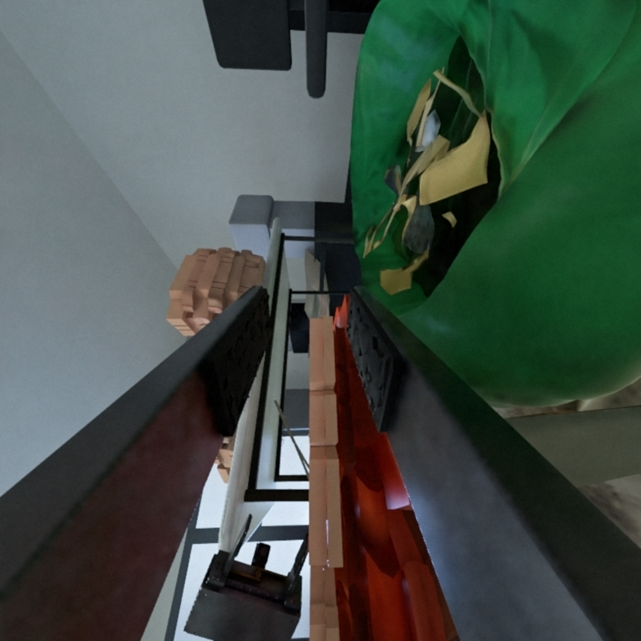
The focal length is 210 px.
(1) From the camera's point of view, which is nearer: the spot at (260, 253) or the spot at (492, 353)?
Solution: the spot at (492, 353)
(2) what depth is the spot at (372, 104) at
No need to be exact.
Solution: 54 cm
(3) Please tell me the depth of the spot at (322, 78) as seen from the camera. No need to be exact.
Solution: 82 cm
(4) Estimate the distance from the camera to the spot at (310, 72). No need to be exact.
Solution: 81 cm
